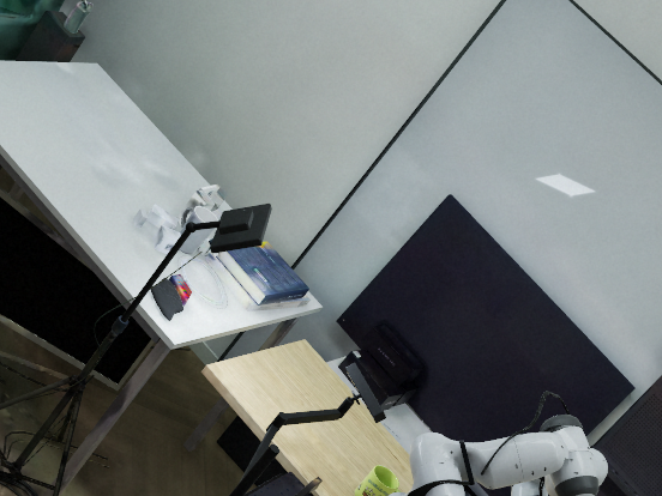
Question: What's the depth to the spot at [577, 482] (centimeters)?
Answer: That's 331 cm.

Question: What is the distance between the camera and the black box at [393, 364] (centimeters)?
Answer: Approximately 472 cm.

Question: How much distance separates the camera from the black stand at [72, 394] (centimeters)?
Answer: It's roughly 405 cm from the lens.

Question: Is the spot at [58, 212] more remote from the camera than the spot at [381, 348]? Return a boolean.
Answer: false

